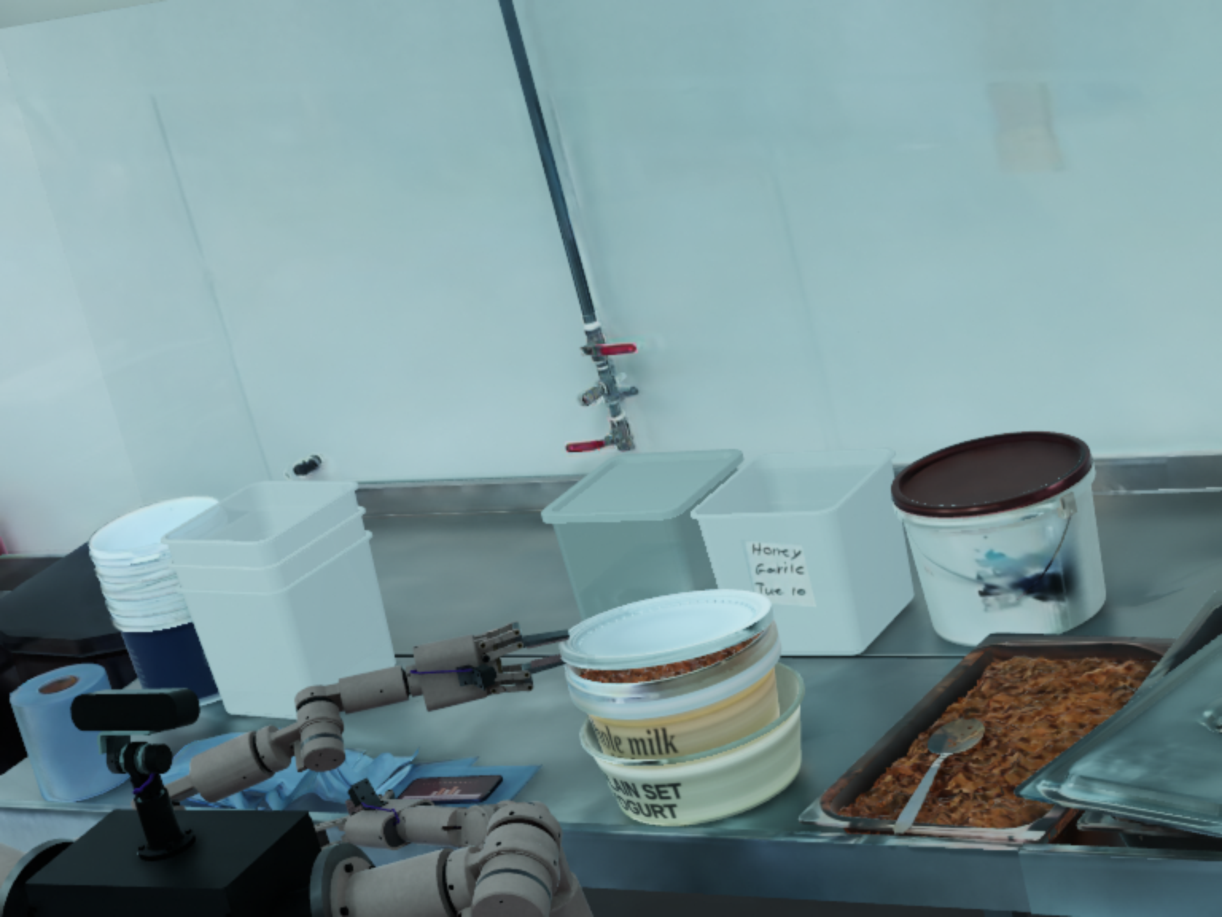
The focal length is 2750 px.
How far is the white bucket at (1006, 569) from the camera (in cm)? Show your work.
Actual size ~ 25.6 cm
Opposite edges: (919, 579), (1099, 545)
Apparent size = sqrt((1099 - 919)**2 + (579 - 545)**2) = 183 px
Distance = focal length * actual size / apparent size = 2750 * 25.6 / 183 = 384.7 cm
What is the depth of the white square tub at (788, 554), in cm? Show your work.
Actual size ~ 29.5 cm
Opposite edges: (711, 567), (904, 541)
Apparent size = sqrt((904 - 711)**2 + (567 - 541)**2) = 195 px
Distance = focal length * actual size / apparent size = 2750 * 29.5 / 195 = 416.0 cm
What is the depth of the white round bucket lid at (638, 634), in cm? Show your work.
Actual size ~ 28.2 cm
Opposite edges: (560, 650), (773, 608)
Apparent size = sqrt((773 - 560)**2 + (650 - 608)**2) = 217 px
Distance = focal length * actual size / apparent size = 2750 * 28.2 / 217 = 357.4 cm
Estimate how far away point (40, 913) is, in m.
3.170
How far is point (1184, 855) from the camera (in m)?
3.091
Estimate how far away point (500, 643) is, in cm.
360.8
